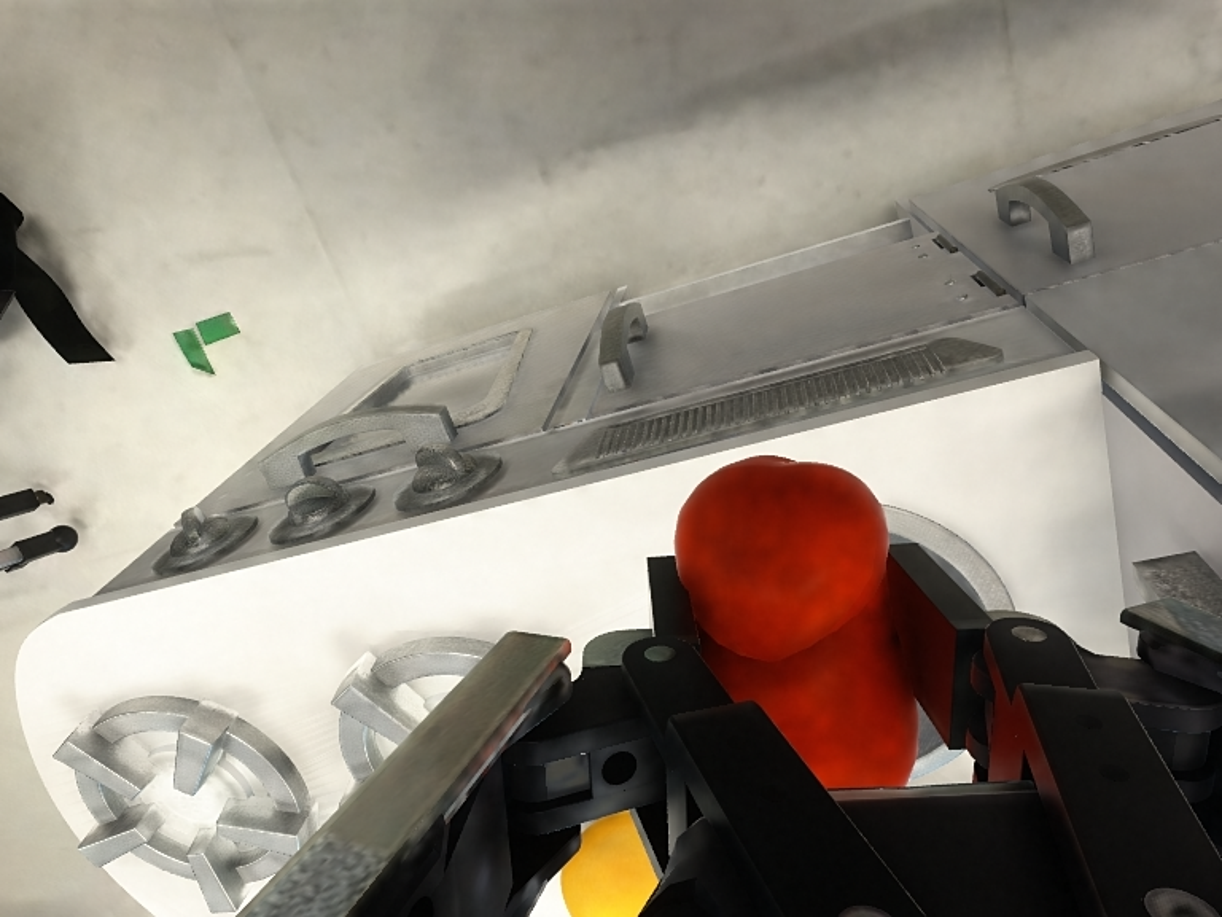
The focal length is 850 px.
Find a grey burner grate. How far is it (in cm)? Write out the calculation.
Pixel: (250, 801)
Edge pixels: (92, 711), (260, 880)
Size in the image = sqrt((260 - 92)**2 + (880 - 711)**2) = 238 px
Physical size ~ 13.5 cm
Distance = focal length * physical size / size in the image = 850 * 13.5 / 238 = 48.2 cm
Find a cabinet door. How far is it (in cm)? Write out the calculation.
Pixel: (848, 322)
Edge pixels: (598, 364), (975, 265)
Size in the image = sqrt((975 - 598)**2 + (364 - 265)**2) = 390 px
Physical size ~ 21.8 cm
Distance = focal length * physical size / size in the image = 850 * 21.8 / 390 = 47.5 cm
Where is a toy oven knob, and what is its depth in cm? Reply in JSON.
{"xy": [207, 534], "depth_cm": 46.0}
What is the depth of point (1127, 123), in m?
0.67
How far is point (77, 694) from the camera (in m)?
0.46
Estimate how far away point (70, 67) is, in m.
0.76
